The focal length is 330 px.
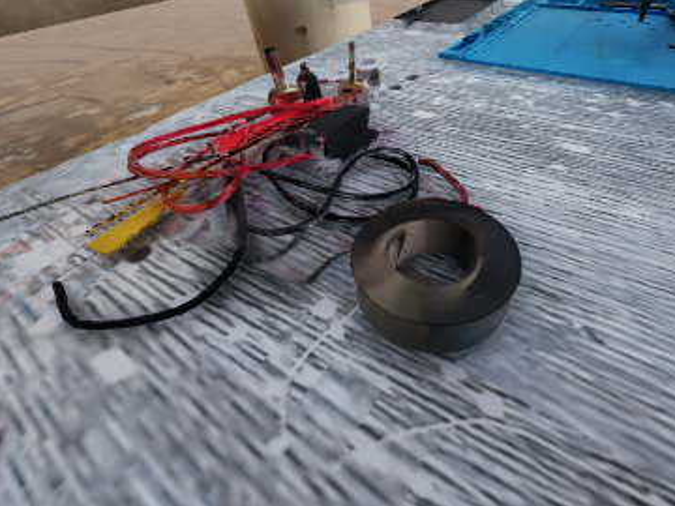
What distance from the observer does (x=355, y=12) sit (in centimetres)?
148.1

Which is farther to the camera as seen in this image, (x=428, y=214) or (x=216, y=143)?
(x=216, y=143)

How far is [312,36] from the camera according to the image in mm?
1480

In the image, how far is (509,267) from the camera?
10.5cm

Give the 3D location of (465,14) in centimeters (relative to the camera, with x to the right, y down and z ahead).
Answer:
(17.0, -31.3, 40.0)

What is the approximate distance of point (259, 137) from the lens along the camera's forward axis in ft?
0.64

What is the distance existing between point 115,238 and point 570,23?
45.9cm

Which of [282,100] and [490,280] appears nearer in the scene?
[490,280]

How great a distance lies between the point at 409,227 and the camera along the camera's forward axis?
12.8 centimetres

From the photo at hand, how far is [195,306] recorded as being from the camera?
0.458 feet

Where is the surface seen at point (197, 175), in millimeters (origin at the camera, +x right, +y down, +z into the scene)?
(-64, -37, 168)

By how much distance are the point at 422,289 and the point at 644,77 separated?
27.3 centimetres

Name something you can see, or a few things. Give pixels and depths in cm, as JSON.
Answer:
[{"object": "black ring", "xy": [375, 283], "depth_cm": 11.0}, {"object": "black phone case", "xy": [464, 15], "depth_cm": 39.5}, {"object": "blue silicone repair mat", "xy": [610, 49], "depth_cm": 26.1}]

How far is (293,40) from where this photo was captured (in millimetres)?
1502

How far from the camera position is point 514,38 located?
1.004ft

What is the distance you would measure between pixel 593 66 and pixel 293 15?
1.52 metres

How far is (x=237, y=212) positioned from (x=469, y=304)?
0.369 ft
